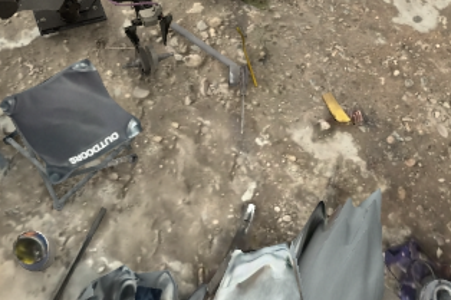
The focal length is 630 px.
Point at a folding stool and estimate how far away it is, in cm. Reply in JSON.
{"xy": [76, 99], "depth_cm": 179.4}
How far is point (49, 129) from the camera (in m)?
1.758
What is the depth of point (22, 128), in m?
1.732
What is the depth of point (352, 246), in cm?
158.0
